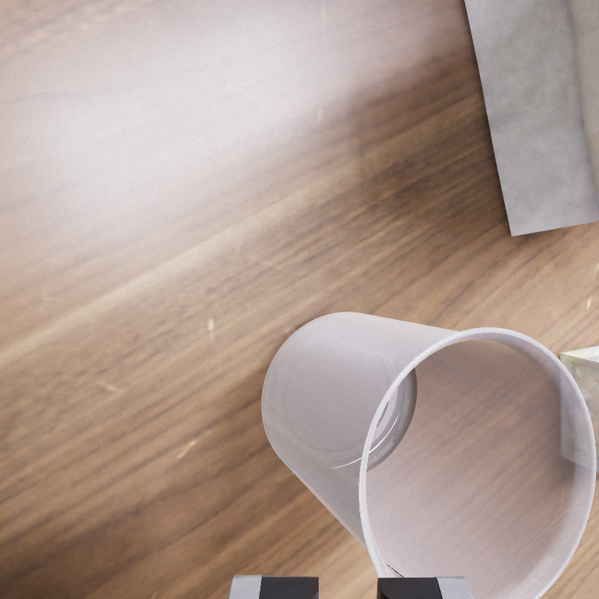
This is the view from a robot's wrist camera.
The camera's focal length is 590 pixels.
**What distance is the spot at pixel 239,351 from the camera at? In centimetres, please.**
22.1

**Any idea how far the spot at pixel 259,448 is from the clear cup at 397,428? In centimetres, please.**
5.9

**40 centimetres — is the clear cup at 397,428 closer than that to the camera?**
yes

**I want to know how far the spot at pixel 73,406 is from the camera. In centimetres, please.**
20.1

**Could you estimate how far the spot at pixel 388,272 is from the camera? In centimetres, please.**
24.1

